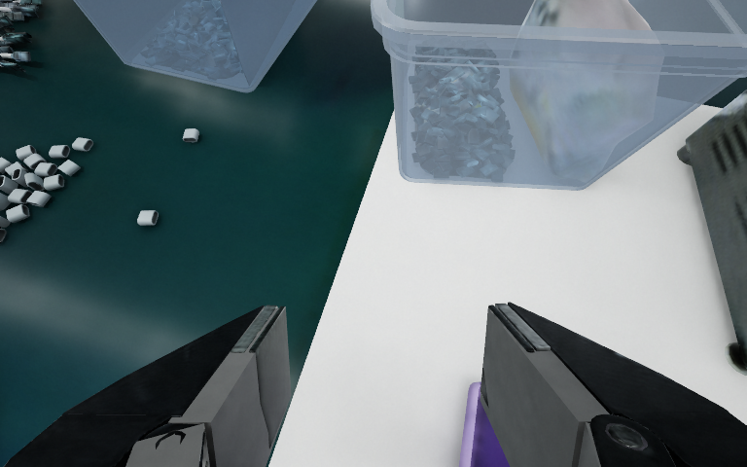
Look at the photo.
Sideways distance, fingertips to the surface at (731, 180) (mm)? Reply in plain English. For the surface at (731, 180): 226 mm right.
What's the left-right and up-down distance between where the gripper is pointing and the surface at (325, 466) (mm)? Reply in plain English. Roughly 27 mm left and 98 mm down.
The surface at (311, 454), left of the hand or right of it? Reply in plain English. Left, no doubt.
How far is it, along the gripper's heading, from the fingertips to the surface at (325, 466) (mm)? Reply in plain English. The surface at (325, 466): 52 mm.
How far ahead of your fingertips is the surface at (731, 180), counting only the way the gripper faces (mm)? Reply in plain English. 128 mm forward.
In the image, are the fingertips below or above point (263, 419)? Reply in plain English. The fingertips appear above point (263, 419) in the image.
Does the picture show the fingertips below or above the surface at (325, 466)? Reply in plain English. In the picture, the fingertips are above the surface at (325, 466).
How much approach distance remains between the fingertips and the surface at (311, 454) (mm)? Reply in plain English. About 55 mm, forward only.
